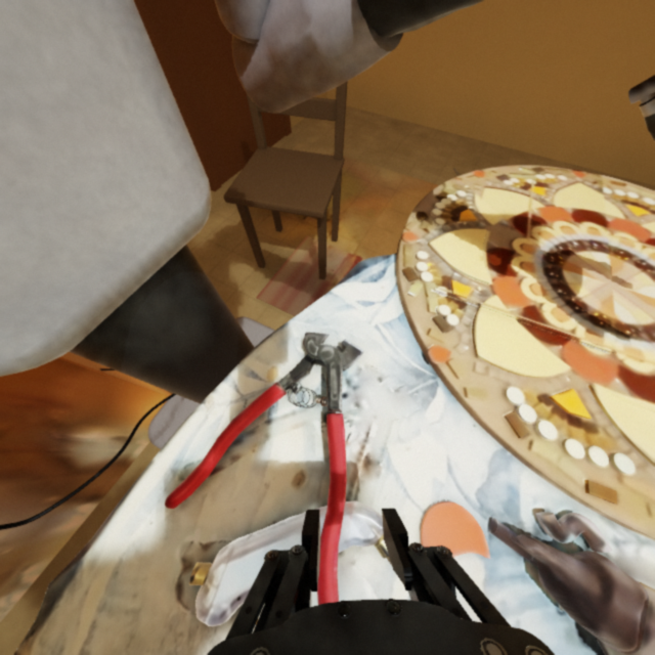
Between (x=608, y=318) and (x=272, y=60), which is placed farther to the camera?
(x=608, y=318)

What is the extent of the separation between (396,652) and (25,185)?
0.191m

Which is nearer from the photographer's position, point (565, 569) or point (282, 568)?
point (282, 568)

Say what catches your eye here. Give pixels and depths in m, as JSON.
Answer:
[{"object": "red handled tile nippers", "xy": [243, 420], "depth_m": 0.210}, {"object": "black power cord", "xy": [91, 479], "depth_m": 0.355}, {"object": "round mosaic board", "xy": [588, 278], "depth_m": 0.296}]

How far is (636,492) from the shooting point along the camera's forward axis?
0.191 metres

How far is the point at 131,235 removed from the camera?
12.8 centimetres

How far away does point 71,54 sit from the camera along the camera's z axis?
8.6cm

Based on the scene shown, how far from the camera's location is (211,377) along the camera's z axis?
0.290 meters

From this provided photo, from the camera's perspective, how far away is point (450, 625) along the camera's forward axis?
67 mm

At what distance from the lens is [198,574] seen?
0.162m

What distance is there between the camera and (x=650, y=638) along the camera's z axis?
0.451ft

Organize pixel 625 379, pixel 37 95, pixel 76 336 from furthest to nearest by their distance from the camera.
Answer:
pixel 625 379, pixel 76 336, pixel 37 95

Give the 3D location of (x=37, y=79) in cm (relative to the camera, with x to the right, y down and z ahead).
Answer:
(-10.0, -8.6, 8.2)

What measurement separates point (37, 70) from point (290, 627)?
0.641 feet

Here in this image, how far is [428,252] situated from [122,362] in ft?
1.155

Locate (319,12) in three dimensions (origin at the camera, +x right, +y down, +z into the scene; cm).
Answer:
(-0.6, -25.3, 19.1)

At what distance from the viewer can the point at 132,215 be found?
125 mm

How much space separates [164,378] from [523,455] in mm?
344
